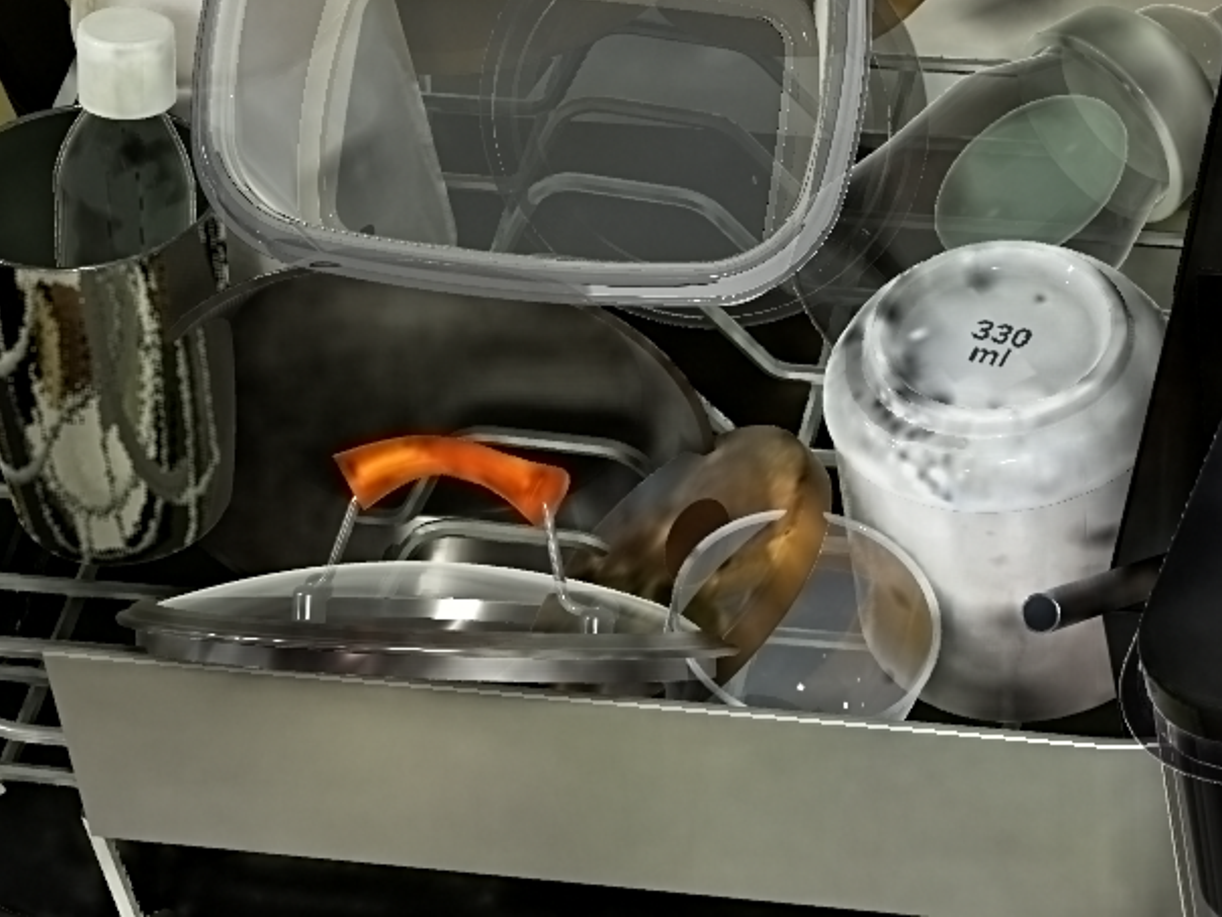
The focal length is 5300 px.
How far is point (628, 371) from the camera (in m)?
1.283
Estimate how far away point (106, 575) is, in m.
1.390
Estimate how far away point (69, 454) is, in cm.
126.4
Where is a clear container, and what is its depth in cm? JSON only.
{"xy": [676, 126], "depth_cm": 128.9}
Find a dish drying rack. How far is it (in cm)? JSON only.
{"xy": [431, 802], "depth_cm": 121.0}
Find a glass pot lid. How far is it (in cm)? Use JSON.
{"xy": [209, 626], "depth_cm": 117.6}
